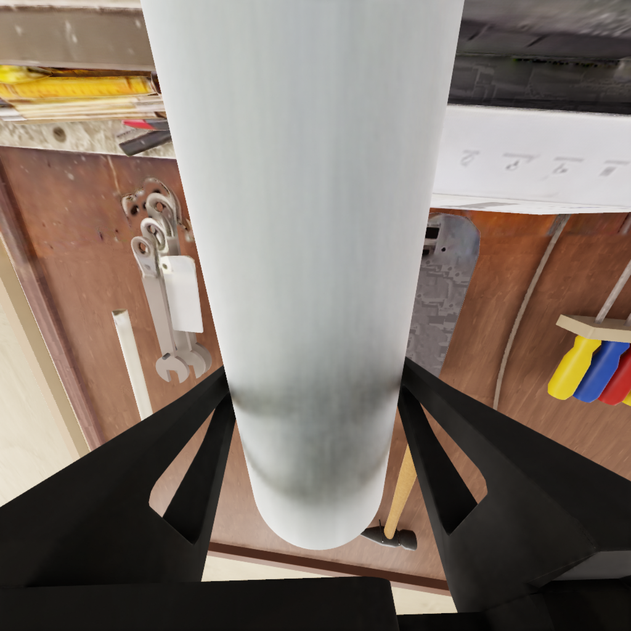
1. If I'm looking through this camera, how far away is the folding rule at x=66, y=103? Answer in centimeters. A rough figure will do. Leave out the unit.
22
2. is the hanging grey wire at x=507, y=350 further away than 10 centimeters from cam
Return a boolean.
True
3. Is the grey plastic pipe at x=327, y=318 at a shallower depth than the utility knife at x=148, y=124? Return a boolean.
True
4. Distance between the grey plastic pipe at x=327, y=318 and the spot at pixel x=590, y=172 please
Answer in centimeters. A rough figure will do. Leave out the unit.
18
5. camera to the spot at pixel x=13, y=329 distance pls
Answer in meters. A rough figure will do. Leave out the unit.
0.41
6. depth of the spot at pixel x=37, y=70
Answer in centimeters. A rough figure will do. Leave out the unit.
21
